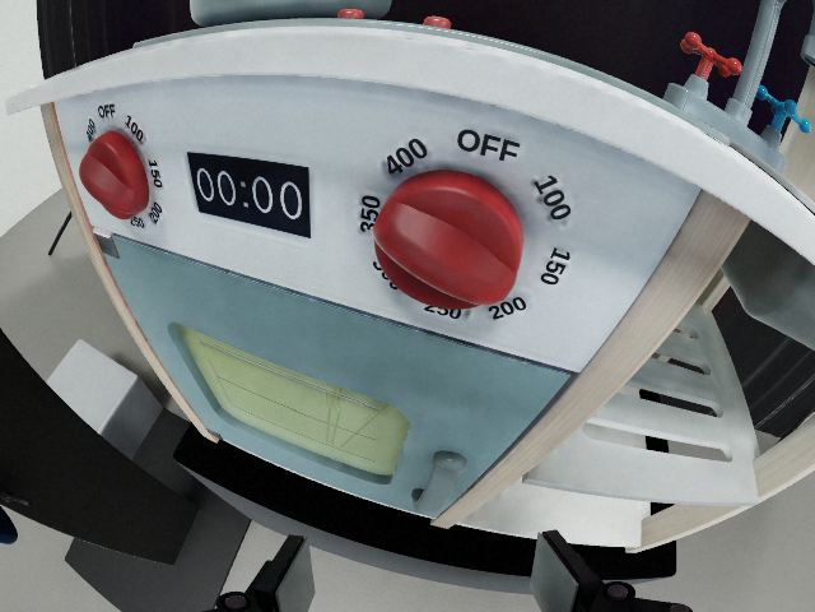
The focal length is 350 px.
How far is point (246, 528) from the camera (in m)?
0.593
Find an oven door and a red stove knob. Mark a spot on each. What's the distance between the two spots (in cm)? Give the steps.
Oven door: at (285, 395), depth ≈ 20.8 cm
Red stove knob: at (433, 251), depth ≈ 7.8 cm
Offset in the image plane ≈ 10.7 cm
Depth offset = 20.8 - 7.8 = 13.0 cm
Straight-line distance = √(offset in the image plane² + depth offset²) = √(10.7² + 13.0²) = 16.8 cm
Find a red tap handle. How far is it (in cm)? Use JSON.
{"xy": [695, 43], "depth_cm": 13.4}
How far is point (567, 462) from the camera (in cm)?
17.8
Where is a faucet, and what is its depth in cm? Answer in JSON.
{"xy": [744, 91], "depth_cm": 14.2}
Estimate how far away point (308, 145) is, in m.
0.084
